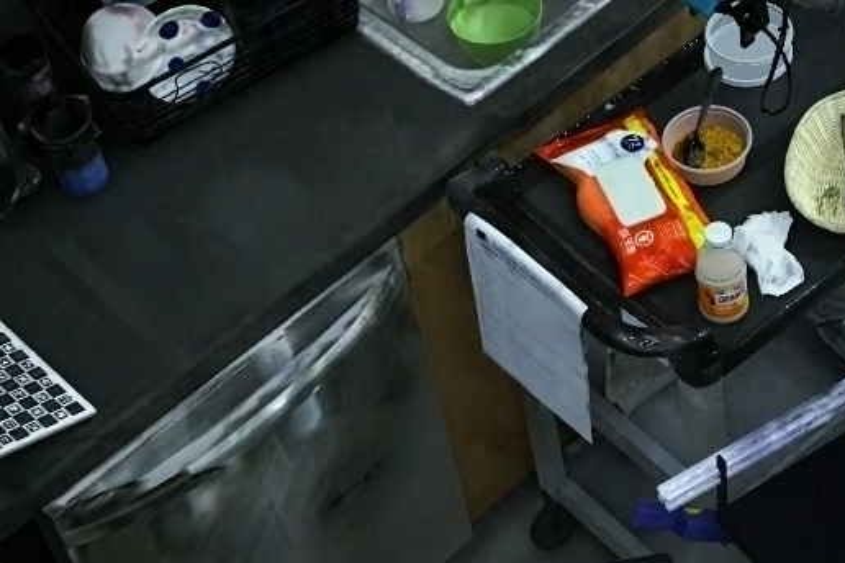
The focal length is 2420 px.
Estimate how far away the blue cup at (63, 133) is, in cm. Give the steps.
Actual size ≈ 13.0 cm
Edge pixels: (63, 94), (63, 189)
Apparent size = 189 − 94 = 95 px
Depth = focal length × actual size / apparent size = 2420 × 13.0 / 95 = 331.2 cm
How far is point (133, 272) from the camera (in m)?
3.139
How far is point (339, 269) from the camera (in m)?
3.129
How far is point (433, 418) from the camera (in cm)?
345.6
